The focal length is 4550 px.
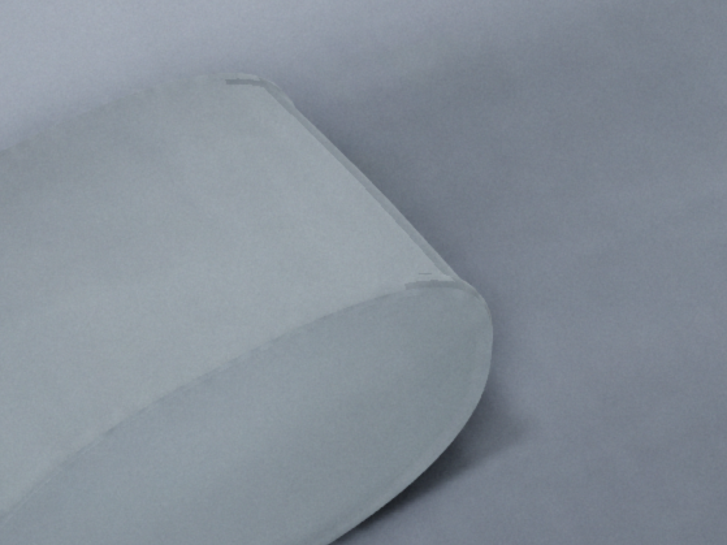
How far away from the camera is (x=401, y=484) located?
1.745 ft

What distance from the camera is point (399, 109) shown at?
0.579 metres

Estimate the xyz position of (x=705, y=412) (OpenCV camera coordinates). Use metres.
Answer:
(0.041, 0.017, 0.544)

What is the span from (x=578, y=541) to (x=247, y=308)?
0.182 ft

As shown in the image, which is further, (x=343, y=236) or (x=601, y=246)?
(x=601, y=246)

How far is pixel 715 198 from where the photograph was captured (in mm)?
568

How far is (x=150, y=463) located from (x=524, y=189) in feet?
0.287

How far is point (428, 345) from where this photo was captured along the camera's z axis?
0.518 meters

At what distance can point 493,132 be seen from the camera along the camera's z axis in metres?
0.576

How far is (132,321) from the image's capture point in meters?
0.499

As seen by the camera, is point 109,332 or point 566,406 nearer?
point 109,332

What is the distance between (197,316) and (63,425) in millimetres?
20

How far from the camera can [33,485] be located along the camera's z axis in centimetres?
48.9

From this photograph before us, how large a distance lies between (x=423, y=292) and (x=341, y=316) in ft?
0.036

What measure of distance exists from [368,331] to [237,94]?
3.7cm

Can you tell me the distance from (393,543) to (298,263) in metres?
0.042

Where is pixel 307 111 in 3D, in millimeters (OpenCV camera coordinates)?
(-7, -21, 579)

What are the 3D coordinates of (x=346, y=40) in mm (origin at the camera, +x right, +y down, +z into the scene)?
(-2, -30, 587)

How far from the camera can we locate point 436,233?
0.564 m

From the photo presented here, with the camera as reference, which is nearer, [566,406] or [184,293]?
[184,293]

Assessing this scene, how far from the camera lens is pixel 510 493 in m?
0.536
